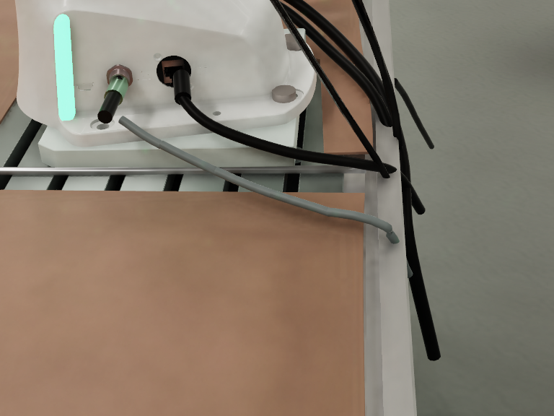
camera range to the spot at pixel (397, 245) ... 58 cm
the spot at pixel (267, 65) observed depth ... 66 cm
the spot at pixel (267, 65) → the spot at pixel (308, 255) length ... 16 cm
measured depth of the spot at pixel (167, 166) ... 65 cm
